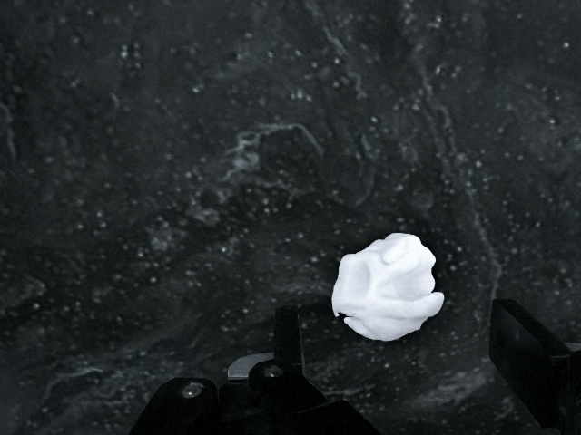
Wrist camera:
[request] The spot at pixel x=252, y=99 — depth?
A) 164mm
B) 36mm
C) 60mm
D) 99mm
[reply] A)
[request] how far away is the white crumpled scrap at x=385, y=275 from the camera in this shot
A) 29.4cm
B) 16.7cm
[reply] B)
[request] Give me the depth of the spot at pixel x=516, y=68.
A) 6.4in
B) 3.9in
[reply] A)
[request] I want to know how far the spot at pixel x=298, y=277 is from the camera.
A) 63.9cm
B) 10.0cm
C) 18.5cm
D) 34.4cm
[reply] C)
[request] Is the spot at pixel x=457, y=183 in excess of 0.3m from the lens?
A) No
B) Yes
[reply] A)
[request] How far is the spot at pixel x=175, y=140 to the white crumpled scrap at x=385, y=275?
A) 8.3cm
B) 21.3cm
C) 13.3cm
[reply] A)
